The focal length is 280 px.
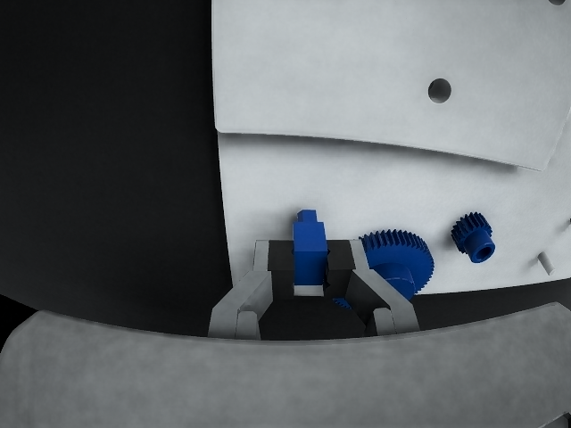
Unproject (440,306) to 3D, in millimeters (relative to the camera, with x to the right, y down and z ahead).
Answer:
(127, 76, 202)

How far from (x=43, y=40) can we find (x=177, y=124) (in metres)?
0.082

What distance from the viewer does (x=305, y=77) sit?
0.080 meters

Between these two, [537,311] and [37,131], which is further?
[37,131]

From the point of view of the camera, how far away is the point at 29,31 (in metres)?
0.073

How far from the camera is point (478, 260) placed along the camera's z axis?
0.124 m

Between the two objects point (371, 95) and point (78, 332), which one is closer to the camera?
point (78, 332)

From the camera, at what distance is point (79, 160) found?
0.391 feet

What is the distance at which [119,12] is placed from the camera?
77 mm

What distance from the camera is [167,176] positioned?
5.00 inches

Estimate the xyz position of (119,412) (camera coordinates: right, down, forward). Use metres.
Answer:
(-0.039, 0.046, 0.047)

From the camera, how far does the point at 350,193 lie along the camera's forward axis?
124 millimetres

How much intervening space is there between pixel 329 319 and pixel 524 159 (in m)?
0.172

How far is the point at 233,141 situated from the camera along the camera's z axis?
0.358 ft

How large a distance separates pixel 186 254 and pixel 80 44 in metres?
0.127

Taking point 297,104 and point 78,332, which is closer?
point 78,332

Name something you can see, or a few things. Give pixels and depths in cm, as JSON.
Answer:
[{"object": "small blue gear", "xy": [475, 226], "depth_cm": 12.3}, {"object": "blue peg", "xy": [313, 264], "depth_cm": 10.5}]

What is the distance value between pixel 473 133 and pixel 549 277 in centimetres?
21.4
